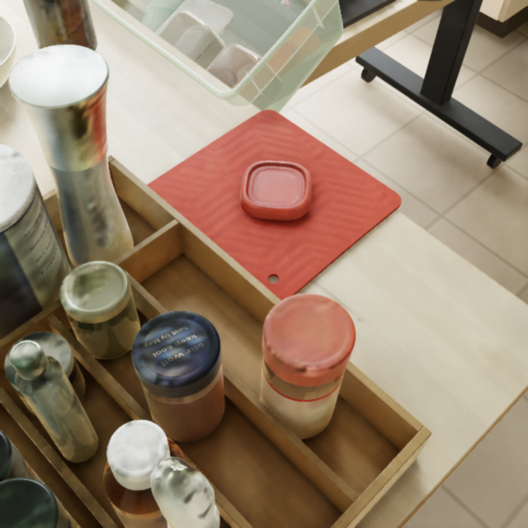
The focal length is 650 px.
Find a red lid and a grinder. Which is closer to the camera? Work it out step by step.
Red lid: pixel (261, 197), depth ~ 61.5 cm
Grinder: pixel (109, 231), depth ~ 53.0 cm
Comparison: 53.0 < 61.5
Closer to the camera: grinder
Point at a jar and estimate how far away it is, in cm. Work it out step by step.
Pixel: (183, 388)
Edge pixels: (142, 389), (221, 362)
Size in the image = sqrt((221 - 142)**2 + (389 - 362)**2) = 83 px
Actual size ~ 5.5 cm
Distance from the camera = focal length * actual size / size in the image = 650 * 5.5 / 83 = 43.1 cm
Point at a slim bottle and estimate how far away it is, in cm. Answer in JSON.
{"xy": [47, 391], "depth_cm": 36.1}
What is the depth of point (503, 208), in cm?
183.6
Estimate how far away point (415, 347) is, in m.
0.539
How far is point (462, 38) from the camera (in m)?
1.749
